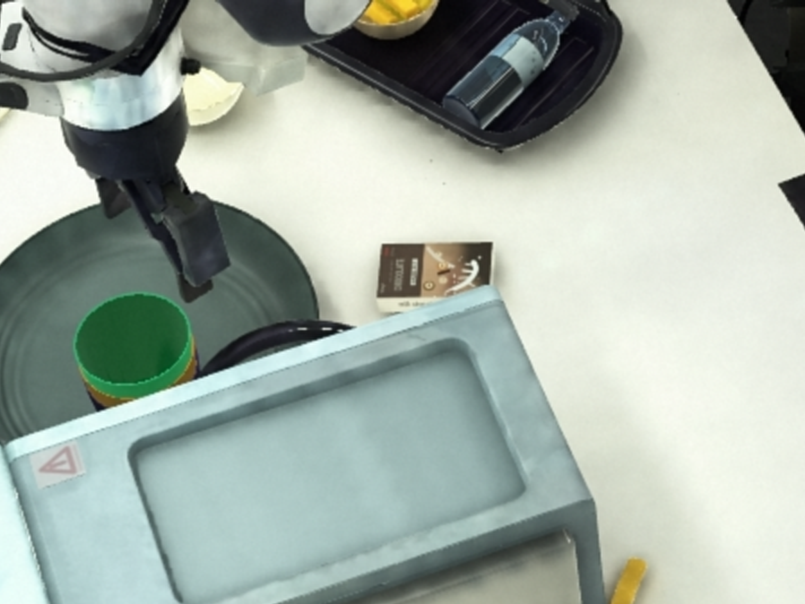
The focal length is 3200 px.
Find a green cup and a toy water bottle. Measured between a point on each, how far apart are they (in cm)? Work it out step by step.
Green cup: at (138, 332), depth ≈ 213.8 cm
Toy water bottle: at (486, 92), depth ≈ 228.2 cm
Difference in the image plane ≈ 29.9 cm
Depth difference = 228.2 - 213.8 = 14.4 cm
Total distance = √(difference in the image plane² + depth difference²) = √(29.9² + 14.4²) = 33.2 cm
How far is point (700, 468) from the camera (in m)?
2.115
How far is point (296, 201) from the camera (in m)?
2.293
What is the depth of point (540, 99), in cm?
231.1
